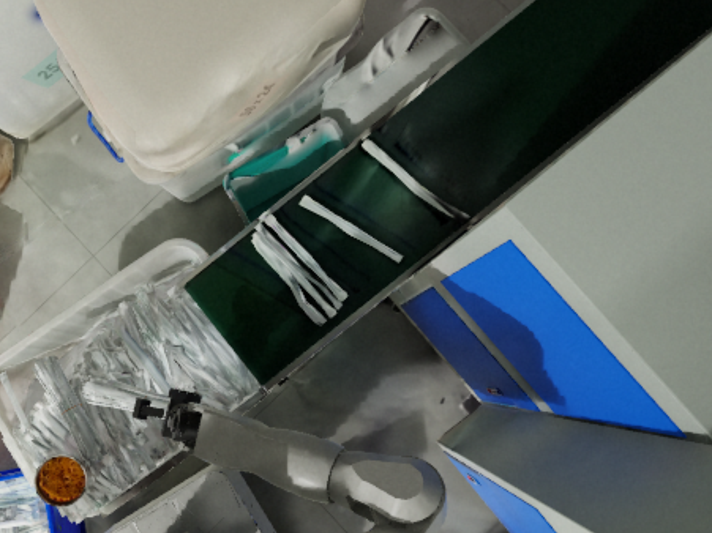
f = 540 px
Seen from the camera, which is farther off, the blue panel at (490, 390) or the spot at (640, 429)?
The blue panel at (490, 390)
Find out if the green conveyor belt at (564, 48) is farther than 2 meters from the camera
No
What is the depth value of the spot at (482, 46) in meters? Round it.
1.5 meters
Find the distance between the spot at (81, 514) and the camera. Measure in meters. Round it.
1.2 meters
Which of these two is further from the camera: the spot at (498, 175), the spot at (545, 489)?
The spot at (498, 175)
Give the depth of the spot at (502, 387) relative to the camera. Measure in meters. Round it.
1.4 meters
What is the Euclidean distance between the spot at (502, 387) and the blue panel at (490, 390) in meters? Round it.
0.1 meters
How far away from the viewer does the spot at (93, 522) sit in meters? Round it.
1.6 meters
